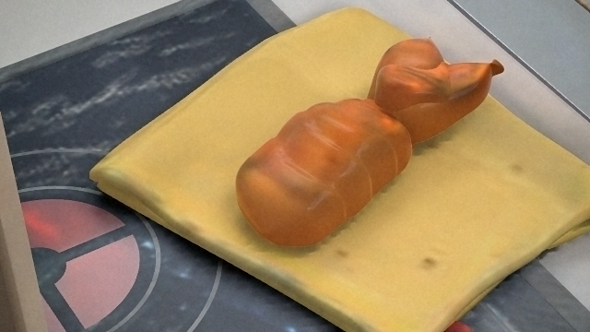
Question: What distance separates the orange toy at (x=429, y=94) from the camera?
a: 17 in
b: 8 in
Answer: a: 17 in

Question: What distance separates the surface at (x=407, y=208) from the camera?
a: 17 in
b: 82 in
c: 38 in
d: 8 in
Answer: a: 17 in

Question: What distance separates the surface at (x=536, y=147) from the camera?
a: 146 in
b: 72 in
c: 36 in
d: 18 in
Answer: d: 18 in

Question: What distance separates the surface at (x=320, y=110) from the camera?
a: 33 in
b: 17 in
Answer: b: 17 in

